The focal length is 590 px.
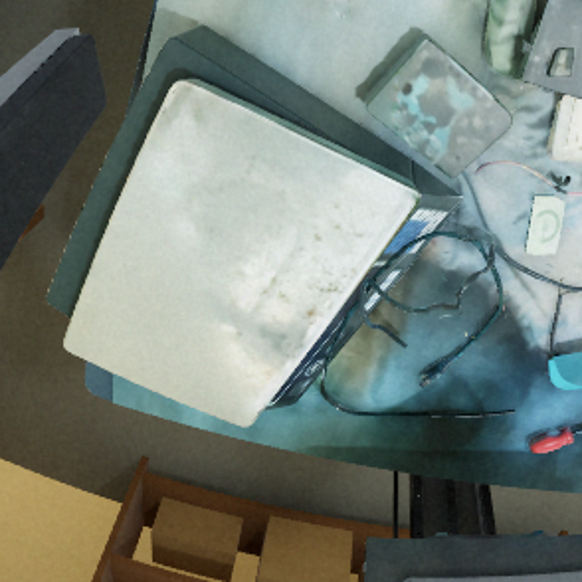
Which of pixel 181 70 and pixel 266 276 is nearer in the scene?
pixel 181 70

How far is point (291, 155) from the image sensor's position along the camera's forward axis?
45.3cm

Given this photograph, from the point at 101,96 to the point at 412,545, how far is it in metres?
0.626

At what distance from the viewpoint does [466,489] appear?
99.5cm

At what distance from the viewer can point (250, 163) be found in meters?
0.461

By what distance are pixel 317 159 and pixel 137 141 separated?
16.4cm

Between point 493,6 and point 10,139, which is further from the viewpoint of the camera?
point 493,6

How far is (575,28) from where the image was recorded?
1.367 ft

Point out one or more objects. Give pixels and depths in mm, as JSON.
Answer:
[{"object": "pale green paper", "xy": [545, 222], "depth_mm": 563}, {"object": "large off-white slab", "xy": [210, 303], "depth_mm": 545}, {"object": "white electrical outlet", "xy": [571, 131], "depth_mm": 492}]

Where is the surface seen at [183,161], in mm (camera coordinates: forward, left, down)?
(467, 90, -104)

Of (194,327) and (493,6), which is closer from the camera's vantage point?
(493,6)

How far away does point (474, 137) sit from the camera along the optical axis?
49.1 centimetres

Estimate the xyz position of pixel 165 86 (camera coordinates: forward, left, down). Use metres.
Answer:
(0.462, 0.109, -0.167)

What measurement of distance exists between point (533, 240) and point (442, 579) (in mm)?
375

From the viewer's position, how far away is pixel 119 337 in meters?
0.584

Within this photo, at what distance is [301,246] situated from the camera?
19.63 inches

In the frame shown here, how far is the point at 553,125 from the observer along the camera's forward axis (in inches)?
19.86

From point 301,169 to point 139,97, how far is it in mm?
155
